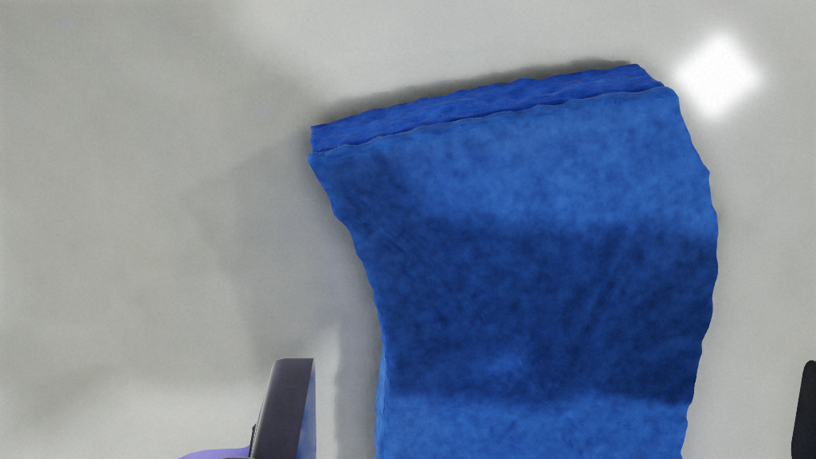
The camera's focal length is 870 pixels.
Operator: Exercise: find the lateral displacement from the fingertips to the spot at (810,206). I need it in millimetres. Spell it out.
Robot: Sixty-one millimetres to the right.
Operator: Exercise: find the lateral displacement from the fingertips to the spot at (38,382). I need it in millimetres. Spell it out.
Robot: One hundred nine millimetres to the left.
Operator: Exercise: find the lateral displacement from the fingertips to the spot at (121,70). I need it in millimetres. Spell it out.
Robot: Eighty-four millimetres to the left.
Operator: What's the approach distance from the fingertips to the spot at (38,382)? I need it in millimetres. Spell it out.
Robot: Twenty-five millimetres.
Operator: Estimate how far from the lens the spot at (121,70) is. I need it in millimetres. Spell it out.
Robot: One hundred seventy-five millimetres.
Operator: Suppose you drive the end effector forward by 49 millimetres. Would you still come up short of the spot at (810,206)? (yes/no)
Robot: No.
